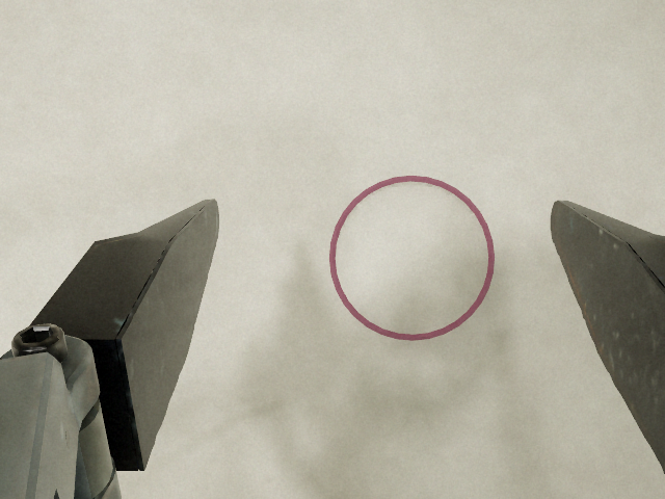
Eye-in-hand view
Q: Who's closer to the camera, the surface at 660,410 or the surface at 356,199?
1. the surface at 356,199
2. the surface at 660,410
A: 2. the surface at 660,410
Q: is the maroon bangle at 448,187 further away than 390 mm from cam
1. No
2. Yes
A: 1. No
Q: Between the surface at 340,229 and the surface at 630,257, which is further from where the shot was taken?
1. the surface at 340,229
2. the surface at 630,257
A: 1. the surface at 340,229
Q: Does the surface at 163,386 appear deeper in the image than the surface at 430,178?
1. Yes
2. No
A: 2. No
Q: What's the range from the camera to the surface at 163,405?
1. 11 mm
2. 95 mm
3. 22 mm
4. 46 mm
A: 2. 95 mm
